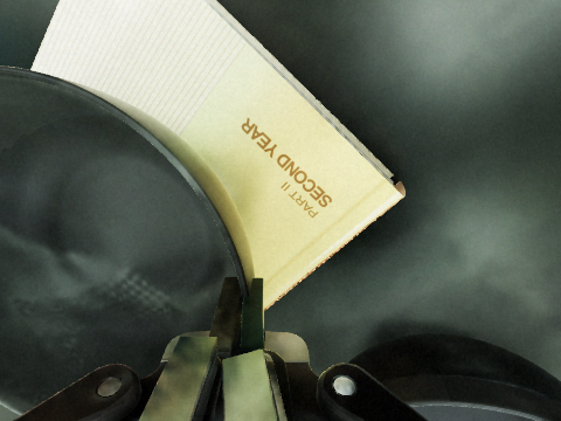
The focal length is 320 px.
From where the picture was taken, pixel [468, 4] is about 157 millimeters away.
Between pixel [459, 409] and pixel [316, 1], the one lying at greater depth is pixel [459, 409].
The camera sees the black bowl at pixel [415, 356] at a depth of 170 millimeters.
